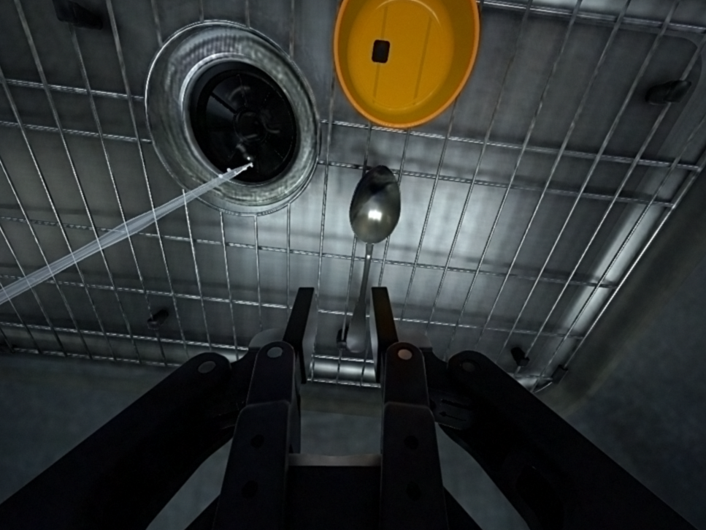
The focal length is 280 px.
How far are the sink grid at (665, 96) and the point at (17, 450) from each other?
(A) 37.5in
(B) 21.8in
B
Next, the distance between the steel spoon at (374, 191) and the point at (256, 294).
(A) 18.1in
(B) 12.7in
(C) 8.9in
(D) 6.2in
D
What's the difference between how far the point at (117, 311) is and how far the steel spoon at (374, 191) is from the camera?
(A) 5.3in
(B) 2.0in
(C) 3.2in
C
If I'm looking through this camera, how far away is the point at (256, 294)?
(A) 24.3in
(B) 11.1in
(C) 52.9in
B
